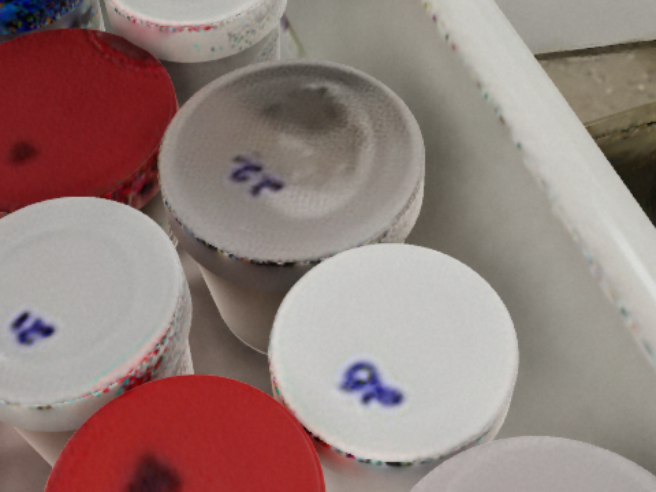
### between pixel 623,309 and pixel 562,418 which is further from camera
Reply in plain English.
Pixel 562,418.

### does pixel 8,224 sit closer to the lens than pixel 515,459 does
Nope

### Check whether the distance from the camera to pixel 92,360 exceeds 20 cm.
Nope

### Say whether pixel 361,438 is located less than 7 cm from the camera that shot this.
Nope

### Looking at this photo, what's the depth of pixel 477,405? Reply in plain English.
The depth is 15.3 cm.

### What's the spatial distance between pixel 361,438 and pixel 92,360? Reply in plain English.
Best guess: 4.6 cm.

